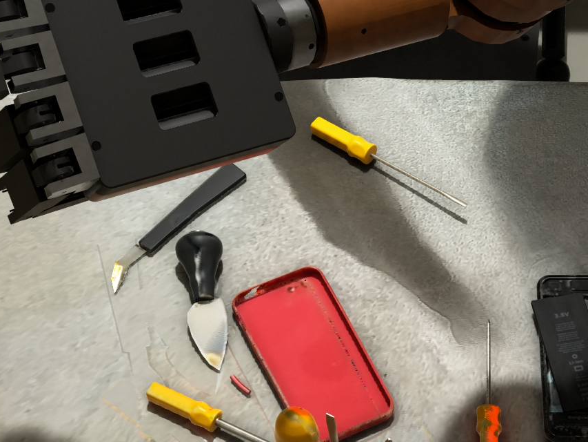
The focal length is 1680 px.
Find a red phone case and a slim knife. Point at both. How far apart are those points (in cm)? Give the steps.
Red phone case: at (330, 358), depth ≈ 121.8 cm
Slim knife: at (176, 217), depth ≈ 129.9 cm
Gap across the image ≈ 15.3 cm
Depth gap = 129.9 − 121.8 = 8.1 cm
Straight-line distance = √(gap across the image² + depth gap²) = √(15.3² + 8.1²) = 17.3 cm
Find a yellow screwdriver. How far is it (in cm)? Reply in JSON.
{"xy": [196, 410], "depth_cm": 118.8}
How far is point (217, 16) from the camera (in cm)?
92.2
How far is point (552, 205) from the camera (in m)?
1.28
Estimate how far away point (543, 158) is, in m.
1.31
